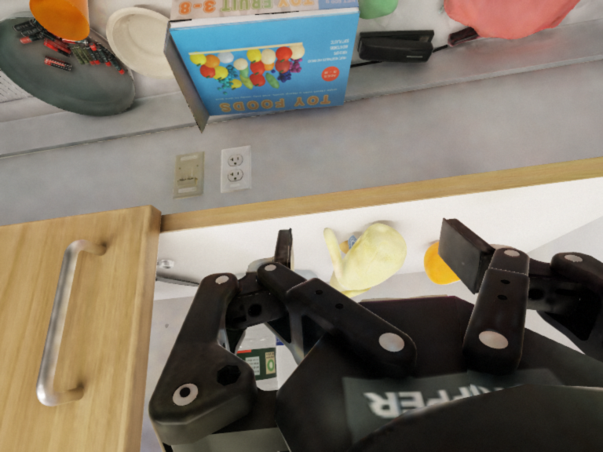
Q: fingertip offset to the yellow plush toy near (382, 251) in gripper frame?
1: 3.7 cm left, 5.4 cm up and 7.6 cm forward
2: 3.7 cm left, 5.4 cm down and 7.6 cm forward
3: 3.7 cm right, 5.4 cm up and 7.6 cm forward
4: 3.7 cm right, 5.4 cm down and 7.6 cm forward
4
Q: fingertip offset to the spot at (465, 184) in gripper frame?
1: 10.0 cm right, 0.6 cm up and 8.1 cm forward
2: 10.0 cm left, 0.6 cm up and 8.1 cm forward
1
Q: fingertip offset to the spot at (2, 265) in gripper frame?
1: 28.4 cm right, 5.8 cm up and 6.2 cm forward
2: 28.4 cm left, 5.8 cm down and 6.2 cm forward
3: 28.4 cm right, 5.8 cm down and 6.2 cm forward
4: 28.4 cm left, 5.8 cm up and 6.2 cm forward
2
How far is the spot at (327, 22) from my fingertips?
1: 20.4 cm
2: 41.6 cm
2
